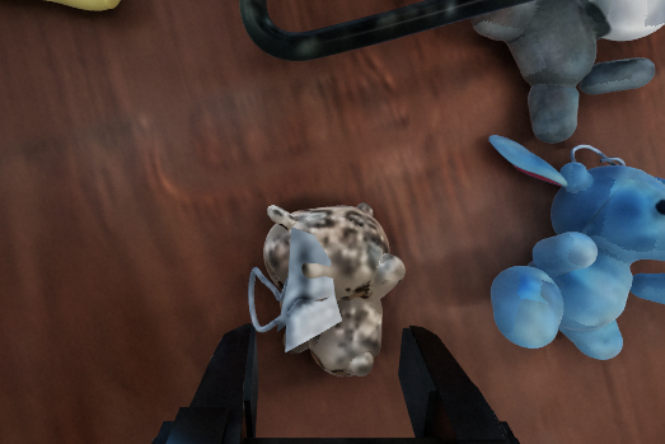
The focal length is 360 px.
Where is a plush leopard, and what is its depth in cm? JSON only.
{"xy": [329, 243], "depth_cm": 12.1}
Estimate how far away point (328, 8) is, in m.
0.151
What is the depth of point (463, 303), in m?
0.154
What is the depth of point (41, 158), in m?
0.153
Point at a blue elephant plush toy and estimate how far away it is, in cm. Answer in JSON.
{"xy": [630, 222], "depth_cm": 11.9}
